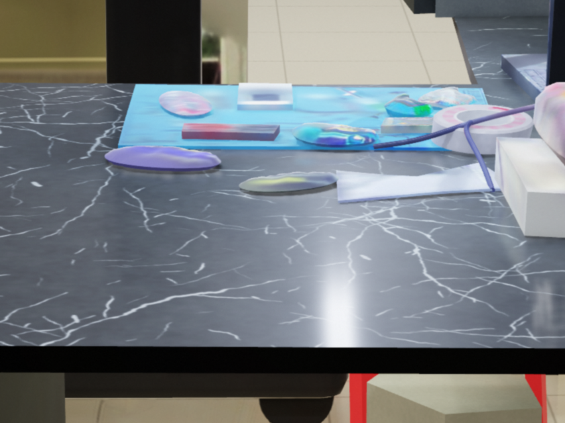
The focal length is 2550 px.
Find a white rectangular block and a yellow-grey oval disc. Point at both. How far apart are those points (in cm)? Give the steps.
White rectangular block: pixel (254, 99), depth ~ 332.3 cm
Yellow-grey oval disc: pixel (276, 186), depth ~ 293.4 cm
Gap across the image ~ 12.5 cm
Depth gap = 332.3 - 293.4 = 38.9 cm
Straight-line distance = sqrt(gap across the image**2 + depth gap**2) = sqrt(12.5**2 + 38.9**2) = 40.9 cm
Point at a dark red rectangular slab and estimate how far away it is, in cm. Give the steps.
Position in the image: (243, 135)
Edges: (181, 131), (279, 132)
Size in pixels = sqrt((279 - 181)**2 + (132 - 131)**2) = 98 px
Physical size ~ 12.2 cm
Distance from the camera = focal length * physical size / size in pixels = 2550 * 12.2 / 98 = 317.4 cm
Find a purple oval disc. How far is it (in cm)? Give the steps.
Position in the image: (164, 157)
Edges: (104, 156), (220, 160)
Size in pixels = sqrt((220 - 104)**2 + (160 - 156)**2) = 116 px
Physical size ~ 14.0 cm
Distance from the camera = focal length * physical size / size in pixels = 2550 * 14.0 / 116 = 307.8 cm
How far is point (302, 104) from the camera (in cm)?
333.6
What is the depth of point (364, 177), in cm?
298.6
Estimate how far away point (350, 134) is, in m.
3.133
